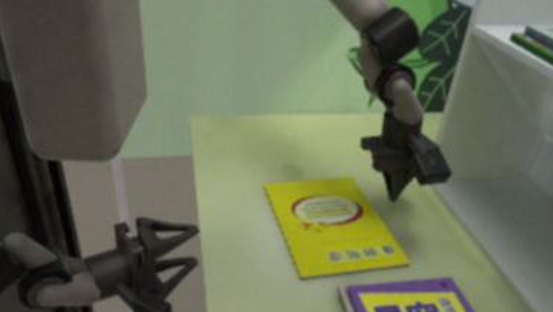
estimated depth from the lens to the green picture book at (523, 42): 645 millimeters
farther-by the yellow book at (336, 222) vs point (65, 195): 104 millimeters
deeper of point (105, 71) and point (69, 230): point (69, 230)
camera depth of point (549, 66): 589 millimeters
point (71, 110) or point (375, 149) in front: point (71, 110)
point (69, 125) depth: 457 millimeters
